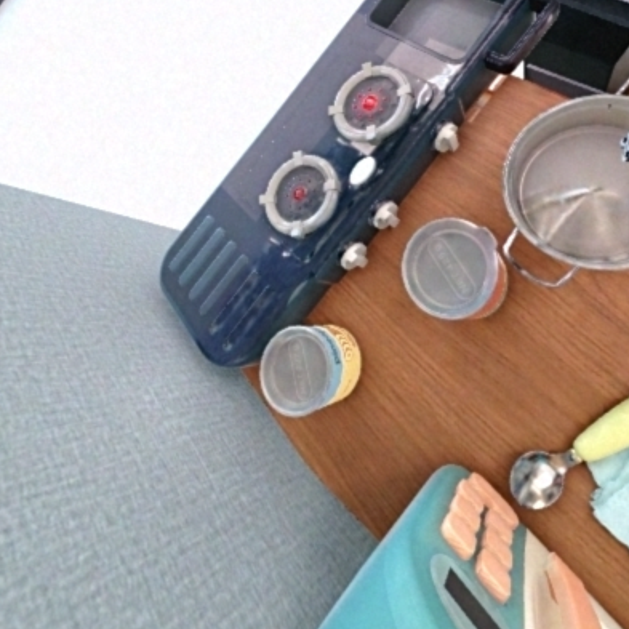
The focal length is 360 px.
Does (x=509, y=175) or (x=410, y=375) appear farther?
(x=410, y=375)

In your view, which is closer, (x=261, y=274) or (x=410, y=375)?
(x=410, y=375)

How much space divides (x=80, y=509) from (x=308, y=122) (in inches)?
12.47

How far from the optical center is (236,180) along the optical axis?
0.382 m

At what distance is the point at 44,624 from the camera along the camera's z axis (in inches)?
8.92

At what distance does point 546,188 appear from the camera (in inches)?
7.56

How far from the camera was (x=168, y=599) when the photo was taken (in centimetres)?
25.9

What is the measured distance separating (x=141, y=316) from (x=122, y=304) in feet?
0.066

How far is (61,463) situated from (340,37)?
403 mm

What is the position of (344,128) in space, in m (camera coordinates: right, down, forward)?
(0.029, -0.179, 0.300)

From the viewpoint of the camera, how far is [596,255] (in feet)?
0.599

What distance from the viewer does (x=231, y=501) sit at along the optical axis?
32.1 cm

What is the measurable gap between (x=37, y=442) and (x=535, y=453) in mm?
311

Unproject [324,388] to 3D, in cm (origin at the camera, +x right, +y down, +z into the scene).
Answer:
(1.5, 4.4, 31.6)

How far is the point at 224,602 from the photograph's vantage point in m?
0.274

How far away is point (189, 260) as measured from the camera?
0.410 metres

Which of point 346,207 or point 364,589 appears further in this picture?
point 346,207
